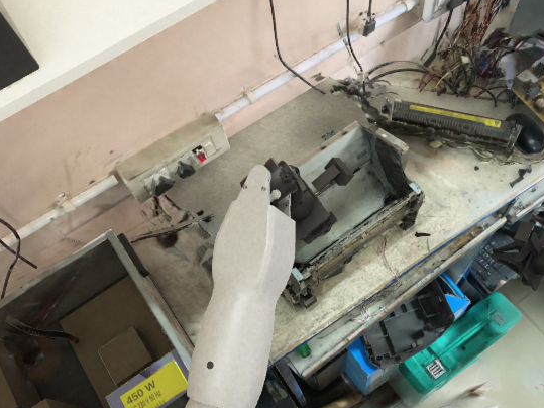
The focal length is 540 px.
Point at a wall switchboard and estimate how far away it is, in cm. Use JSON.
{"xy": [143, 170], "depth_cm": 106.6}
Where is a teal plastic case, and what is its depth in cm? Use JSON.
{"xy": [427, 375], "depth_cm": 149.4}
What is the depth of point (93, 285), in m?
1.077
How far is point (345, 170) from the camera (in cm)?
87.6
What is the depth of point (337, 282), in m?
1.066
